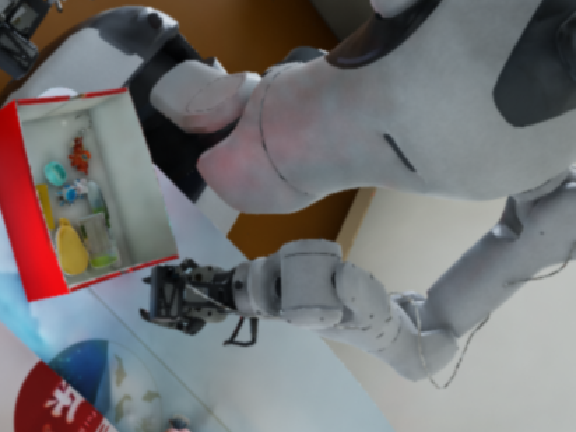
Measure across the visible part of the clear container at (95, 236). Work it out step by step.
Physical span ≈ 6.3 cm
Edges: (89, 215), (102, 255)
Span in pixels = √((102 - 89)² + (255 - 215)²) = 42 px
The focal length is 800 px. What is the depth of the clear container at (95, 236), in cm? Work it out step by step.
Depth = focal length × physical span / span in pixels = 800 × 6.3 / 42 = 120.0 cm
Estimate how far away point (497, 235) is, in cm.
116.9
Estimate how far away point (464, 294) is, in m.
1.176
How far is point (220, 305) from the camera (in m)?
0.976
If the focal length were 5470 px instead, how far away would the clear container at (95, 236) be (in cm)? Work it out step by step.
Depth = focal length × physical span / span in pixels = 5470 × 6.3 / 42 = 820.5 cm
